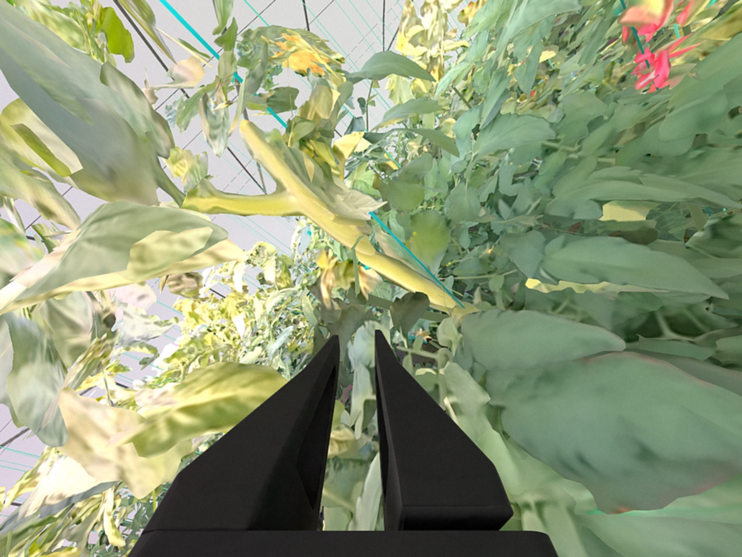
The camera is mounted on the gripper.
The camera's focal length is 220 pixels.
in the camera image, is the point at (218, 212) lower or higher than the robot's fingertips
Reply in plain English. The point at (218, 212) is higher in the camera image.
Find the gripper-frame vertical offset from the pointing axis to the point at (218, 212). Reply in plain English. In the wrist view, the vertical jog that puts the tool tip in line with the point at (218, 212) is 2.3 inches up.
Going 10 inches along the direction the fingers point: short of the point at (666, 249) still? No.
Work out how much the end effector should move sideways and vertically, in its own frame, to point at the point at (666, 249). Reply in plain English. The in-plane displacement from the gripper axis to the point at (666, 249) amounts to 15.4 inches right and 0.8 inches down.
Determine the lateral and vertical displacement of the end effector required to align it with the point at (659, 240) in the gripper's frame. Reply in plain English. Aligning the claw with the point at (659, 240) in the gripper's own frame takes 15.7 inches right and 0.6 inches down.
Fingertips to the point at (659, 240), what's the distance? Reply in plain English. Straight-line range from the fingertips to the point at (659, 240): 17.6 inches.
